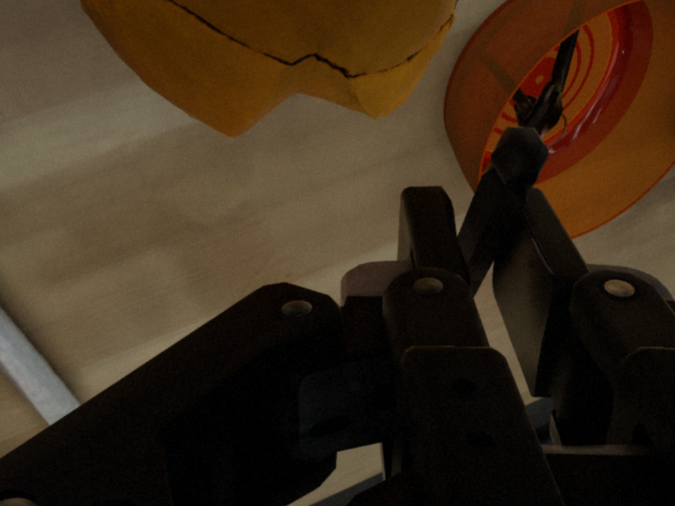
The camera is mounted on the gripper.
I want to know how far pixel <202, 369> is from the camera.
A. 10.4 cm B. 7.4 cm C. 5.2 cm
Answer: A.
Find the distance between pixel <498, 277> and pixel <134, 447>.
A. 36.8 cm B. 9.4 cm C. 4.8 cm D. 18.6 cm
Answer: B.
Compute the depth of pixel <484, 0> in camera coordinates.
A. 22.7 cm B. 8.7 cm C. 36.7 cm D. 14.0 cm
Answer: C.
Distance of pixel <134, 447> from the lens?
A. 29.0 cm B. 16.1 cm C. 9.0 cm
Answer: C.
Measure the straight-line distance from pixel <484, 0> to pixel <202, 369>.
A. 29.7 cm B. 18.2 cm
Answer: A.
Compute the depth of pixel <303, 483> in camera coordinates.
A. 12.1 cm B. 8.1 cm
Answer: A.
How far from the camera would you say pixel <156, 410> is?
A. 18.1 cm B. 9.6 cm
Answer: B.
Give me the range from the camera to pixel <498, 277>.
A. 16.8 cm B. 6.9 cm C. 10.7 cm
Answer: A.
